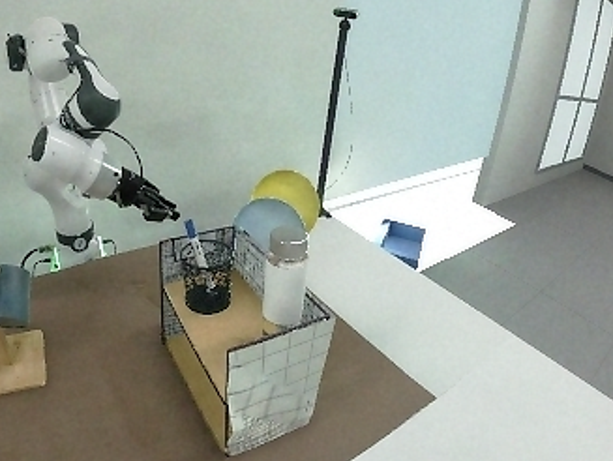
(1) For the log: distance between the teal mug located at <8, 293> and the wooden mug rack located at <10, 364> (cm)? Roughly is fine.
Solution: 19
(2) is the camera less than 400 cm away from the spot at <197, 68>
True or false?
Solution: True
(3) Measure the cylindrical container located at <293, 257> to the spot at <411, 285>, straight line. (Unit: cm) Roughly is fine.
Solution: 65
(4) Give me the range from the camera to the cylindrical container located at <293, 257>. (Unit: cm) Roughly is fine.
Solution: 55
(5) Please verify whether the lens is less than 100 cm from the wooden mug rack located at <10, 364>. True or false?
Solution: True
